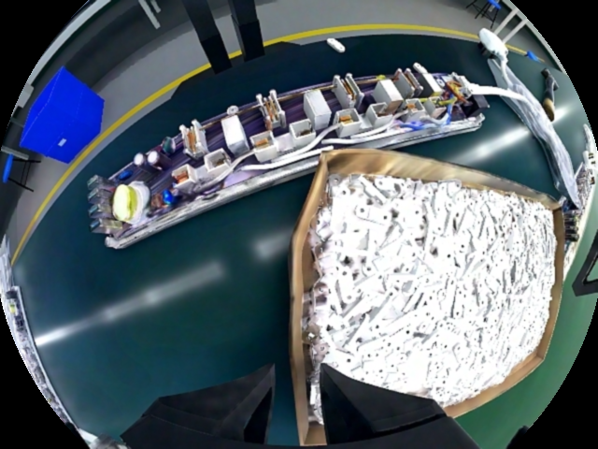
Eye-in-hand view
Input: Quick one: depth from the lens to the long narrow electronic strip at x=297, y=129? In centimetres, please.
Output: About 11.6 cm from the camera.
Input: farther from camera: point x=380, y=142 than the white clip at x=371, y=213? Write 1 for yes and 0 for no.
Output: 1
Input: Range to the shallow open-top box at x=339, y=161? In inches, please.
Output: Roughly 4.1 in from the viewpoint.
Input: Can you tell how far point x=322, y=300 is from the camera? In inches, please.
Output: Roughly 4.1 in.
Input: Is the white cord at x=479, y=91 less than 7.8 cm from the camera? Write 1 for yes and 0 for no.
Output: 0
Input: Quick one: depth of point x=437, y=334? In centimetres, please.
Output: Point x=437, y=334 sits about 10.4 cm away.
